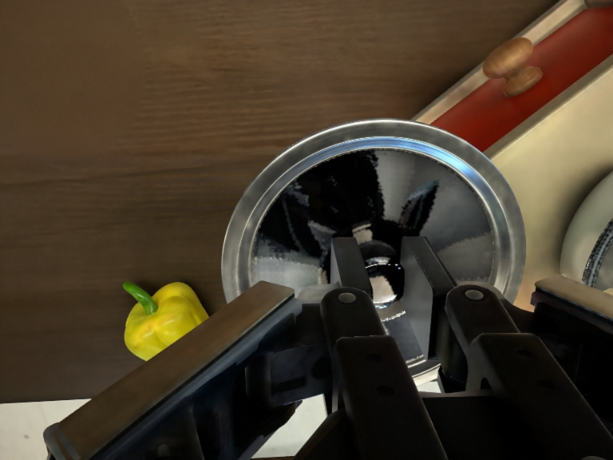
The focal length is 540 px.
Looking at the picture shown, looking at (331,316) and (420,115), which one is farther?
(420,115)

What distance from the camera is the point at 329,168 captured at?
16.4cm

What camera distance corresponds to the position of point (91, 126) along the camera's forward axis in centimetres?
30.3

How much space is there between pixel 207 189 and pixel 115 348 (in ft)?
0.42

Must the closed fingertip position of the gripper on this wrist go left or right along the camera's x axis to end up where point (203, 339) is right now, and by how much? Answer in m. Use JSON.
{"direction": "left", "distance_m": 0.042}

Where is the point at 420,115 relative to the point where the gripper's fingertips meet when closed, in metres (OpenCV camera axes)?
(0.041, -0.075, 0.131)

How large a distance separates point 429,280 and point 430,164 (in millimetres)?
43

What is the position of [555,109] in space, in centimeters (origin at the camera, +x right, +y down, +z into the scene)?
(9.2, -4.4, 20.1)

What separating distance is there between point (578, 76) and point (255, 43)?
6.25 inches

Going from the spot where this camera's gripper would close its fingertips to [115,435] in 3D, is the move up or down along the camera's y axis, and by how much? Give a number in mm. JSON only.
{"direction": "down", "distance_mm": 19}

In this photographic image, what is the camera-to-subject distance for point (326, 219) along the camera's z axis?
169mm

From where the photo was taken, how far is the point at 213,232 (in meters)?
0.33

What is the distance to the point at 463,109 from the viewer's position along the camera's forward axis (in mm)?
283

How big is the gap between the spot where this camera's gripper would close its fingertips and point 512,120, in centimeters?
10.2

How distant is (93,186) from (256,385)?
0.23 metres

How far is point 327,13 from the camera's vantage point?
28.7 cm

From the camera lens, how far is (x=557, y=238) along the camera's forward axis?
22.0 centimetres

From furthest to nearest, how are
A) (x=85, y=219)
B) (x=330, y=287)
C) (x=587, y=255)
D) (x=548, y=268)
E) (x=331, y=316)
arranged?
(x=85, y=219) > (x=548, y=268) > (x=587, y=255) > (x=330, y=287) > (x=331, y=316)

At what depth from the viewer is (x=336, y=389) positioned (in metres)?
0.10

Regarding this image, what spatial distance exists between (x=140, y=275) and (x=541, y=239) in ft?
0.77

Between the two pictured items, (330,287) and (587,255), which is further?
(587,255)

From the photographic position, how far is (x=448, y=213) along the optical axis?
17.1 cm

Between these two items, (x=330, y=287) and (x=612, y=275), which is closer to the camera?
(x=330, y=287)

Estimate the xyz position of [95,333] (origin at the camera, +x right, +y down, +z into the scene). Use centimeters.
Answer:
(-13.7, 6.7, 35.4)

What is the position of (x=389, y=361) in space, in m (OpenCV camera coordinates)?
(0.015, 0.023, 0.096)

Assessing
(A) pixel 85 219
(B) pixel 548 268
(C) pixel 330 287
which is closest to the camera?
(C) pixel 330 287

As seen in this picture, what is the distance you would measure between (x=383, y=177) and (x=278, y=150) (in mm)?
156
